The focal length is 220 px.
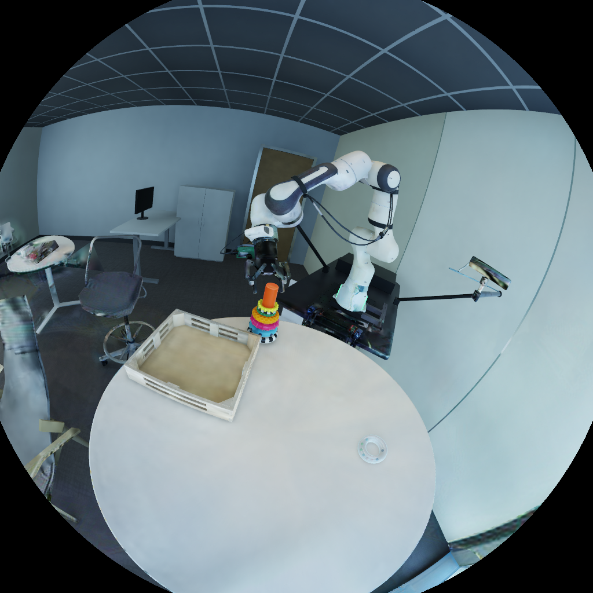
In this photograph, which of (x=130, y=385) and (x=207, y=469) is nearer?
(x=207, y=469)

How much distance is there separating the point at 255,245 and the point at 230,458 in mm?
608

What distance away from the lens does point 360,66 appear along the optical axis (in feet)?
3.319

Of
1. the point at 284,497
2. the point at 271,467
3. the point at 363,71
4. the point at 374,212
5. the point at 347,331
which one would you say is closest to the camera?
the point at 284,497

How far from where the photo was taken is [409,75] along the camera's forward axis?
2.950ft

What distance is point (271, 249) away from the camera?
680 mm

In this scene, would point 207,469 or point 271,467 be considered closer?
point 207,469

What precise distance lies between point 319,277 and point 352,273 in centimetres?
47.8

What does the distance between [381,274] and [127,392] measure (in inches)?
67.13

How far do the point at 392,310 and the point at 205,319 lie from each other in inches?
44.67

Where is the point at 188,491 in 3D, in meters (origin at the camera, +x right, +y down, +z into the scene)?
(-0.206, 0.372, 0.270)

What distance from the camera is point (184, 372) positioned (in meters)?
0.517

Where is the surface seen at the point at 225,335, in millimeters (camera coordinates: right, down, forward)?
(-228, 124, 681)

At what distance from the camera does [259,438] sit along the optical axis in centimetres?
42.5

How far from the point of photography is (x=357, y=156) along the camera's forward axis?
64.0 centimetres

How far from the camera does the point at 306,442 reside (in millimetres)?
443

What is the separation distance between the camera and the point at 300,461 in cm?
39.6
